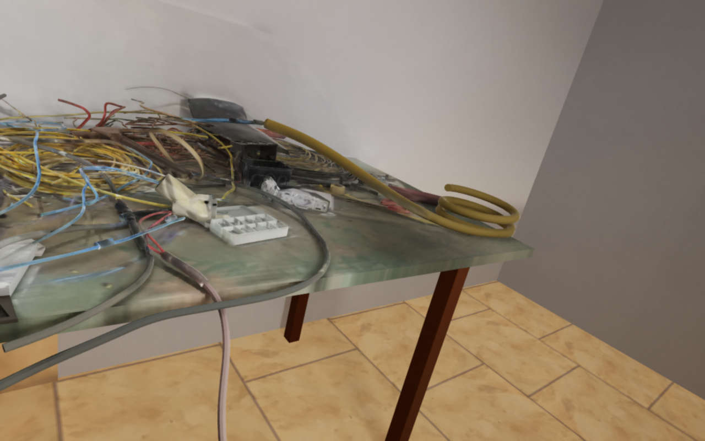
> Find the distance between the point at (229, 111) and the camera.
1.077m
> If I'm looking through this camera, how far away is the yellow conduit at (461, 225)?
0.837m
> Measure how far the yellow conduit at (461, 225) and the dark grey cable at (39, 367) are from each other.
0.710m
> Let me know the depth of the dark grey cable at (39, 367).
0.319m
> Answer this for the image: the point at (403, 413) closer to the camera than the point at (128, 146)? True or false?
False
